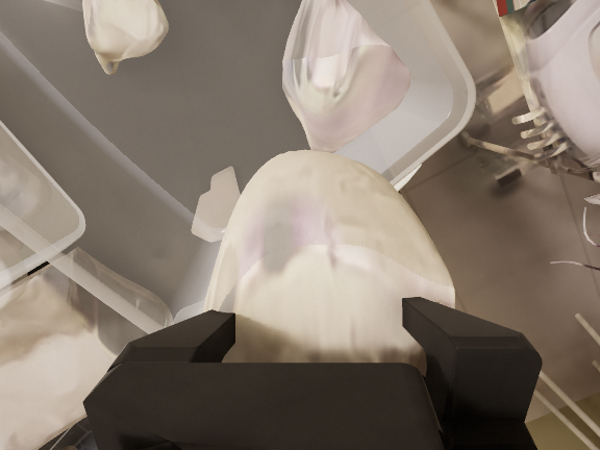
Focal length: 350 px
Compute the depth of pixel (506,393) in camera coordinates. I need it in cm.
It's roughly 8.0 cm from the lens.

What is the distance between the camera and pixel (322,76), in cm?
Roughly 24.0 cm.

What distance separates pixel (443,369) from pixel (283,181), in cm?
Roughly 8.1 cm.

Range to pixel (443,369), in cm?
Roughly 8.4 cm from the viewpoint.

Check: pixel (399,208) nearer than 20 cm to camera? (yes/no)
yes

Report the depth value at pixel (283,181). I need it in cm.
Close to 13.2 cm.

